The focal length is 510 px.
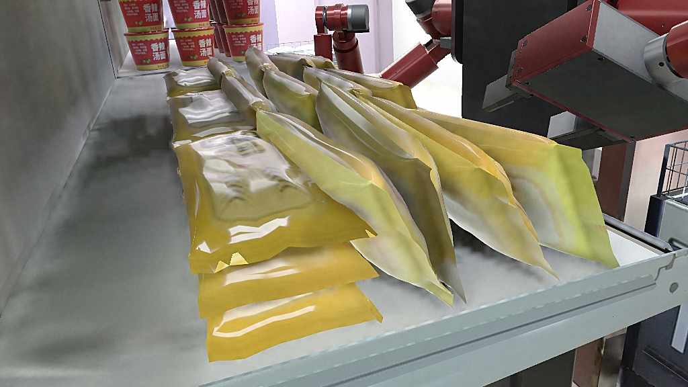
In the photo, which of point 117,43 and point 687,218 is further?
point 117,43

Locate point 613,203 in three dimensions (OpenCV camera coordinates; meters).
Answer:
(0.736, 0.027, 1.393)

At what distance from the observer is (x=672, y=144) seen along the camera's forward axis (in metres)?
1.31

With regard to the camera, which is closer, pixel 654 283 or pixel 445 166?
pixel 445 166

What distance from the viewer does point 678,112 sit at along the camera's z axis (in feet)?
1.39

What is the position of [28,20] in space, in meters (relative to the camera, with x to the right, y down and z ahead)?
(-0.310, -0.170, 0.502)

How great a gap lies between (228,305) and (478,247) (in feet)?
0.59

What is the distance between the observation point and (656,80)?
1.300 ft

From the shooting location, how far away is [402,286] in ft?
1.00

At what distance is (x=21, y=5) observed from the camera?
19.06 inches

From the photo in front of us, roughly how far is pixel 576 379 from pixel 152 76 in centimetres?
157.6

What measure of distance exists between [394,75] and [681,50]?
0.97m

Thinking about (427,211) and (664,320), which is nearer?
(427,211)

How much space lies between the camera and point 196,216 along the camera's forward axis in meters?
0.26

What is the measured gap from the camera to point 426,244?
28.1 cm

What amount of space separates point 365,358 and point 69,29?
69.3cm

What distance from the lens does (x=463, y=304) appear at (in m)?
0.28
